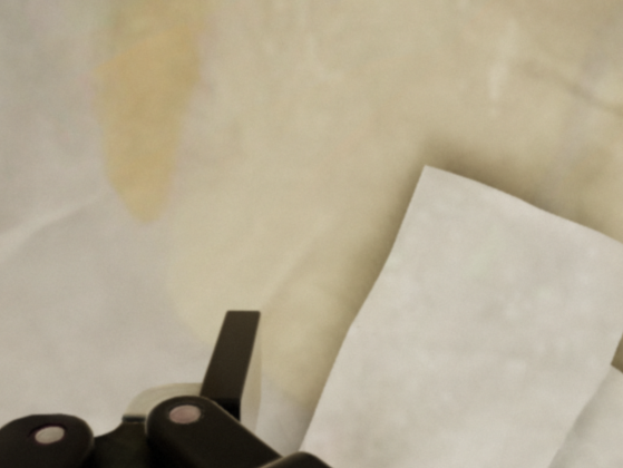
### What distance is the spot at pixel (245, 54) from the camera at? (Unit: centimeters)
17.9

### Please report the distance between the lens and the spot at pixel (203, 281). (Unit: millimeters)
207

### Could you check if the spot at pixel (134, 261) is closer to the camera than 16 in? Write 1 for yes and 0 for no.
1

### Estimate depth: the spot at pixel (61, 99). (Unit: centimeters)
17.5

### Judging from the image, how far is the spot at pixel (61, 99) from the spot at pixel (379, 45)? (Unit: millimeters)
75

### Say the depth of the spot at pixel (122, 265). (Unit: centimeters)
20.1

